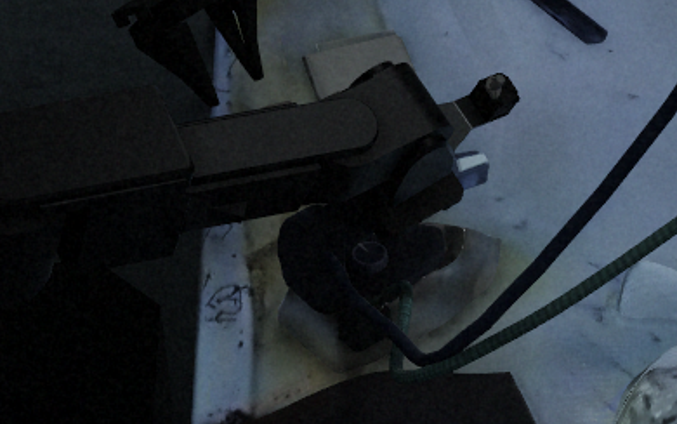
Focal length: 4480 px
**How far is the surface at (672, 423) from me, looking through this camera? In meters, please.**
3.24

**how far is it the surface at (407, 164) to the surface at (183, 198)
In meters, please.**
0.19

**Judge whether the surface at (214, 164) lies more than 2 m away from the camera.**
yes

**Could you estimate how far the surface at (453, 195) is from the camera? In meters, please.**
3.26

